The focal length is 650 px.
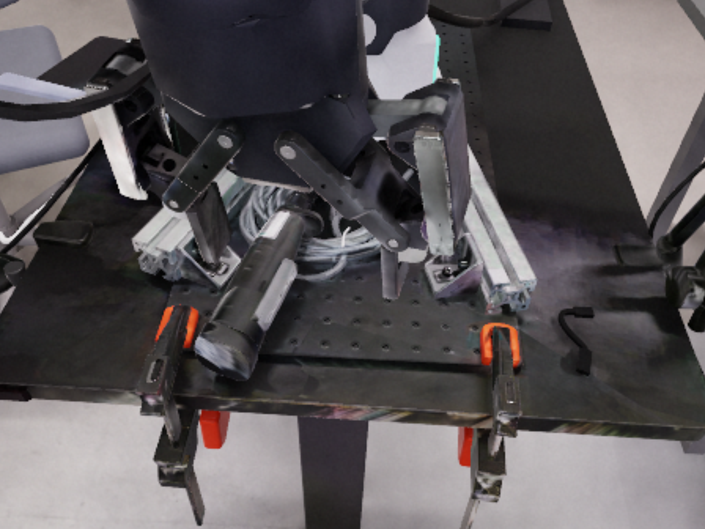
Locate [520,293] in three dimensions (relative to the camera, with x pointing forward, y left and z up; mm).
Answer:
(569, -148, -26)

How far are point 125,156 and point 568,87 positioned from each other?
72.1cm

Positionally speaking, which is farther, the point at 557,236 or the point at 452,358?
the point at 557,236

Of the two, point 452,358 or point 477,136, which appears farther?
point 477,136

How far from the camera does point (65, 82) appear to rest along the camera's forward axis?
0.653 m

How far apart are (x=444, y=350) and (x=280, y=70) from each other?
37.8cm

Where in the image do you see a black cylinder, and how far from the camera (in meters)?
(274, 277), 0.537 meters

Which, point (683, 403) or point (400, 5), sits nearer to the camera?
point (683, 403)

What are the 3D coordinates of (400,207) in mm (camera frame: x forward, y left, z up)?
(270, -20, 24)

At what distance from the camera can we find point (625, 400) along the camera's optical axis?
518mm

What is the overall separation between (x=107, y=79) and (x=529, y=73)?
0.737 m

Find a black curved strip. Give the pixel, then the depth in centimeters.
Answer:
(584, 364), 53.5 centimeters

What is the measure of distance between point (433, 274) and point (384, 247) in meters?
0.317

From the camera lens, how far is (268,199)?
665 millimetres

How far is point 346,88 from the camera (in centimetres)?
21.8

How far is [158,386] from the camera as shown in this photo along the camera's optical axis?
0.466 metres

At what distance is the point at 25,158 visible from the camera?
1.200m

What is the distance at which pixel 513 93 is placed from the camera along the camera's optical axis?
0.841 metres

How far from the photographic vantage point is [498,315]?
22.17 inches
